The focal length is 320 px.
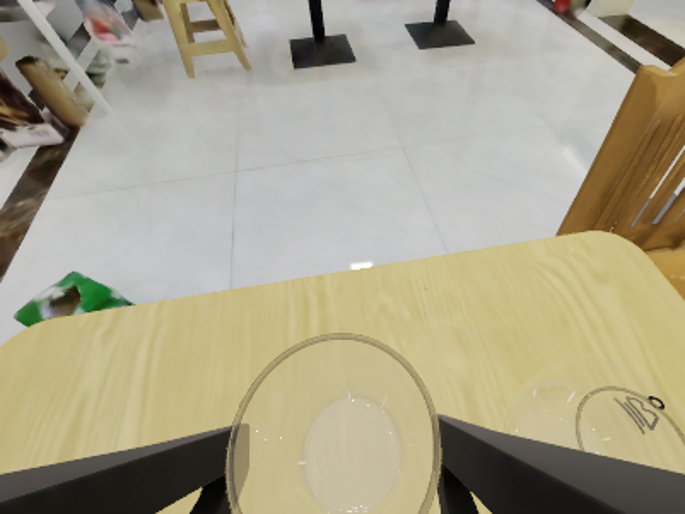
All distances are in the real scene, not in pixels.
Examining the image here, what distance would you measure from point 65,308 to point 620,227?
148.2 cm

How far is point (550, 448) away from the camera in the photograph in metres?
0.045

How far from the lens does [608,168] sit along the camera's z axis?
41.4 cm

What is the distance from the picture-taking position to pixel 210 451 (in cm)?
8.0

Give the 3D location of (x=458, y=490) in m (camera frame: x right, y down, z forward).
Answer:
(0.030, 0.055, 0.076)

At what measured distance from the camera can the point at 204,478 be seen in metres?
0.077

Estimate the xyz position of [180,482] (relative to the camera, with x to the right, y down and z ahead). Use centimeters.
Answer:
(-2.9, 4.3, 6.9)

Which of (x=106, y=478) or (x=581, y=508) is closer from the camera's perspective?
(x=581, y=508)

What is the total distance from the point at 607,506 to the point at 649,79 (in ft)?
1.779

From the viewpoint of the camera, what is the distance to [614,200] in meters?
0.519

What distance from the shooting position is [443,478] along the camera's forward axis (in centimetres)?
7.8

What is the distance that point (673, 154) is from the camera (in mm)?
463

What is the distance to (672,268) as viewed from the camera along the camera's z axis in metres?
0.606

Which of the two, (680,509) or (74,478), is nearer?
(680,509)

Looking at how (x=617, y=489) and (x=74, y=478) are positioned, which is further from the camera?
(x=74, y=478)

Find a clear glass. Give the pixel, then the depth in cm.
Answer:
(328, 407), 15.2 cm
